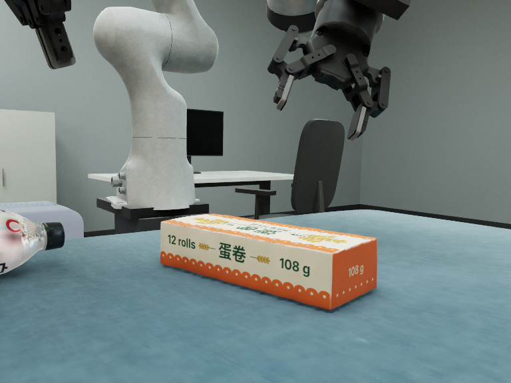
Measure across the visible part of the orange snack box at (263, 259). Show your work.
True size ≈ 23.5 cm
Opposite edges: (160, 244), (377, 277)
Size in pixels = √((377 − 160)² + (277 − 244)²) = 219 px
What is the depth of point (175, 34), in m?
0.88
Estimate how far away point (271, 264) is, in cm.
41.4
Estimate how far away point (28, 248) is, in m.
0.47
